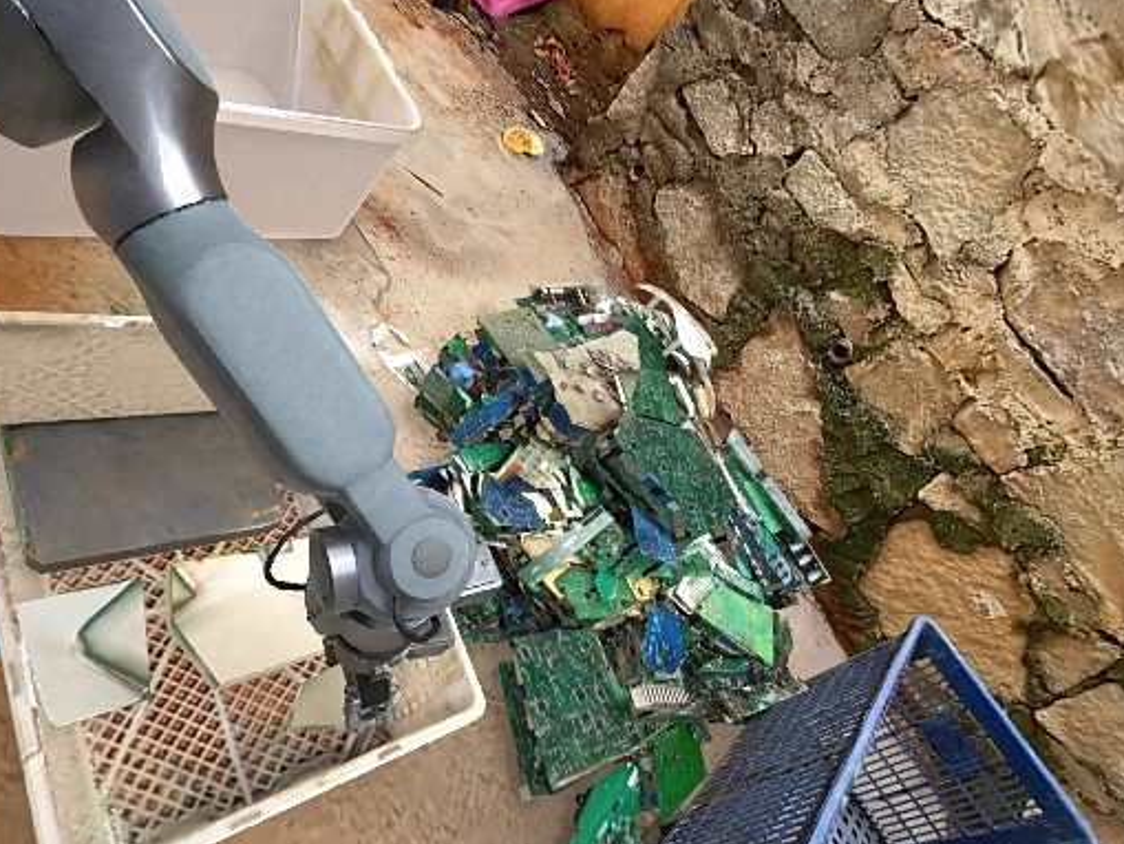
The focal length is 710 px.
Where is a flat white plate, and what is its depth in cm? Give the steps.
Position in the image: (93, 644)
Opposite edges: (77, 590), (105, 713)
Size in pixels = sqrt((105 - 77)^2 + (713 - 590)^2) = 126 px
Physical size ≈ 12.1 cm
Depth = focal length * physical size / size in pixels = 710 * 12.1 / 126 = 68.2 cm
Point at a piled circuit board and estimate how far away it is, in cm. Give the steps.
Position in the image: (581, 716)
Opposite edges: (536, 634), (597, 770)
Size in pixels = sqrt((597 - 536)^2 + (770 - 634)^2) = 149 px
Physical size ≈ 17.7 cm
Depth = focal length * physical size / size in pixels = 710 * 17.7 / 149 = 84.3 cm
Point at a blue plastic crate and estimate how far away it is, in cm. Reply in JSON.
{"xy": [769, 787], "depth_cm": 87.4}
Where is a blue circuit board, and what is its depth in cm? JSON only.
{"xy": [652, 535], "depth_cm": 97.9}
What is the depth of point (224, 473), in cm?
80.2
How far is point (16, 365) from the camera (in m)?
0.649
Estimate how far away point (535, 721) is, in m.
0.837
